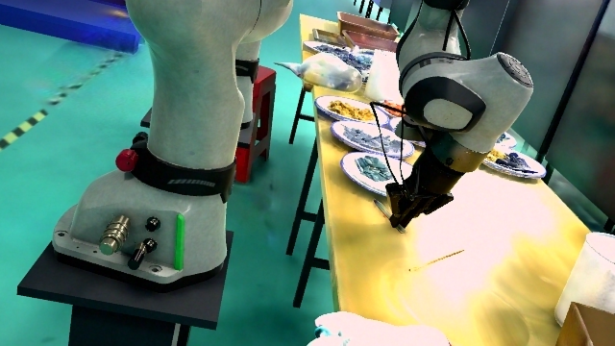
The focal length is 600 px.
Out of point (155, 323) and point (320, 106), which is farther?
point (320, 106)

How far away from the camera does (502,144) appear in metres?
1.706

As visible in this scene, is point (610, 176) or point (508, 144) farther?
point (610, 176)

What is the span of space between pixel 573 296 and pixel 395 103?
109.2cm

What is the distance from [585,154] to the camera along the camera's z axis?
2.714 metres

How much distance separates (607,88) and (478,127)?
2.082 meters

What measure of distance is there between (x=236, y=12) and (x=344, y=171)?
0.631 meters

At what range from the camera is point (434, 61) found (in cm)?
85.5

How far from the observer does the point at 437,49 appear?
87.7cm

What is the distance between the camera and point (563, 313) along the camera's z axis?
89.8 centimetres

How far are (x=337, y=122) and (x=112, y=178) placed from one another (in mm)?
832

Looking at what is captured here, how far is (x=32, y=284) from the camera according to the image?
701 millimetres

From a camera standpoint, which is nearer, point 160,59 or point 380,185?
point 160,59

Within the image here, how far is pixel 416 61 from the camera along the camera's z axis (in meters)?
0.870

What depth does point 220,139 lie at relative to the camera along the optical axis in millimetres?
720

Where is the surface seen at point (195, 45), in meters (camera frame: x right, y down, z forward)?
(-0.115, -0.131, 0.620)

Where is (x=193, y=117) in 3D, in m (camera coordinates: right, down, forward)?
(-0.131, -0.063, 0.693)

